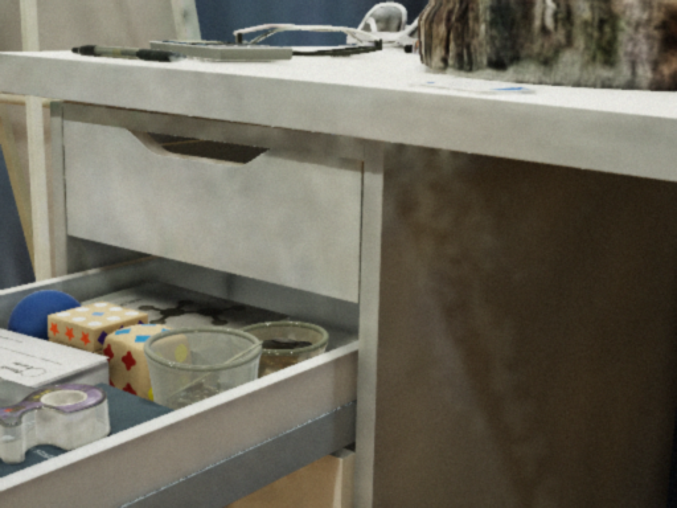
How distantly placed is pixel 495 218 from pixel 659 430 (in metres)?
0.490

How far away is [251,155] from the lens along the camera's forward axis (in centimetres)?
109.7

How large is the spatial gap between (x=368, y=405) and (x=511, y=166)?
0.755ft

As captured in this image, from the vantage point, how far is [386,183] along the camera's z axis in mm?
727

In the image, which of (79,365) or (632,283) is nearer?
(79,365)

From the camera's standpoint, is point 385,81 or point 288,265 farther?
point 288,265

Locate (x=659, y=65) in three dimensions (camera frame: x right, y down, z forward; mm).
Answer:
(212, -124, 714)

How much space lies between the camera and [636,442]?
116.5cm

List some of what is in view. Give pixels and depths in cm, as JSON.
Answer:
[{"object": "wooden cube", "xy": [78, 327], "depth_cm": 82.4}, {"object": "calculator", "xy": [188, 46], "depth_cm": 92.0}, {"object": "closed drawer", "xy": [277, 242], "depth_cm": 79.5}]

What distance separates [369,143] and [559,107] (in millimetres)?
154

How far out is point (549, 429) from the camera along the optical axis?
98.8cm

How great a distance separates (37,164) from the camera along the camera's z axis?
1.332 meters

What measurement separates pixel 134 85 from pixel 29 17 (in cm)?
52.8

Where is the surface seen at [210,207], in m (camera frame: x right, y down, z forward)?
(-0.098, -0.036, 0.832)

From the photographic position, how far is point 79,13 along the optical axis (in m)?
1.689

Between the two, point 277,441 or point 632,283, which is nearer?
point 277,441

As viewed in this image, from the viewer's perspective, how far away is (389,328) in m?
0.757

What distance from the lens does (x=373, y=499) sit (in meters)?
0.777
